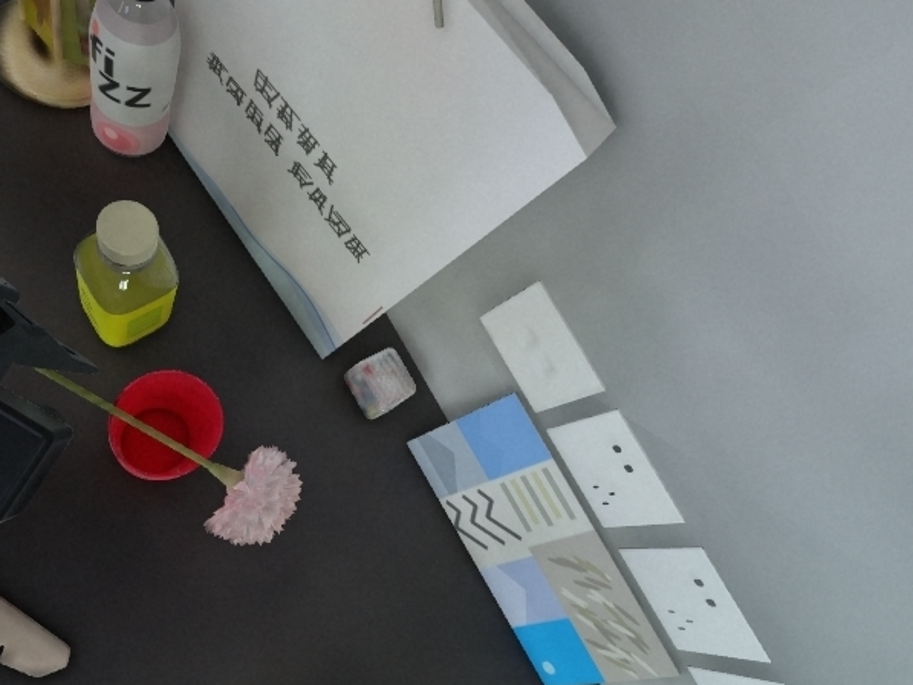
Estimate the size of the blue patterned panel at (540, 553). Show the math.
True size ≈ 24.8 cm
Endpoints: (461, 417), (615, 681)
Size in the image = √((615 - 461)² + (681 - 417)²) = 306 px
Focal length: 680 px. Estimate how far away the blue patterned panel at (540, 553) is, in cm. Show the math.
Depth = focal length · true size / size in the image = 680 · 24.8 / 306 = 55.1 cm
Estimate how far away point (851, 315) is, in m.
0.314
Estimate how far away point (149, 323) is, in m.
0.516
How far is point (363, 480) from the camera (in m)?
0.596
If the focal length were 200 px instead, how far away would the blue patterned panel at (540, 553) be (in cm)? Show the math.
Depth = focal length · true size / size in the image = 200 · 24.8 / 306 = 16.2 cm
